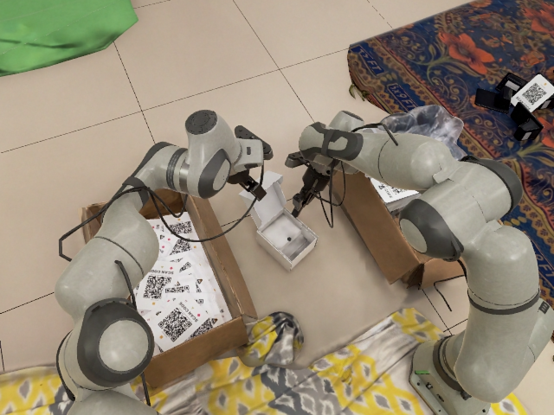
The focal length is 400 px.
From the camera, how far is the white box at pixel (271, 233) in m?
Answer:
1.25 m
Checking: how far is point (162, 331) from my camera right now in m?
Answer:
1.09 m
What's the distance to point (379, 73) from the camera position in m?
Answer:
1.69 m
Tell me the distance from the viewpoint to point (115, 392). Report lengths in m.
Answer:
0.60 m
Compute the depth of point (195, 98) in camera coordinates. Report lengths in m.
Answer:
1.58 m
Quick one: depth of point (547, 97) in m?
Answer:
1.53 m
